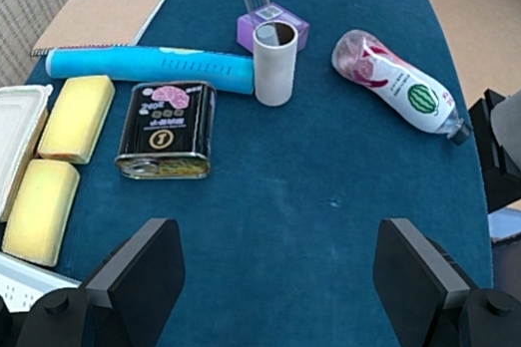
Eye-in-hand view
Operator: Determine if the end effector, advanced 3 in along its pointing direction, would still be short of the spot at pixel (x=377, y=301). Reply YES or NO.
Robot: YES
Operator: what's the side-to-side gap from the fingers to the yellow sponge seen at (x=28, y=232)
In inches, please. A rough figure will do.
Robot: left: 10 in
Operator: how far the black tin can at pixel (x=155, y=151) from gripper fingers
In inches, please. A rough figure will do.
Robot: ~9 in
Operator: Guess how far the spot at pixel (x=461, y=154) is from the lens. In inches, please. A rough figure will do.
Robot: ~15 in
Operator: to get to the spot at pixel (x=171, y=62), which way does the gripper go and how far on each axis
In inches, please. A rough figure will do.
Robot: left: 5 in, then up: 4 in, then forward: 11 in
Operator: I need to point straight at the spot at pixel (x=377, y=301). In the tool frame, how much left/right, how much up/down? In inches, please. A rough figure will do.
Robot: right: 4 in, then down: 6 in
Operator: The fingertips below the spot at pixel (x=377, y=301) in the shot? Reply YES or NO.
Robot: NO
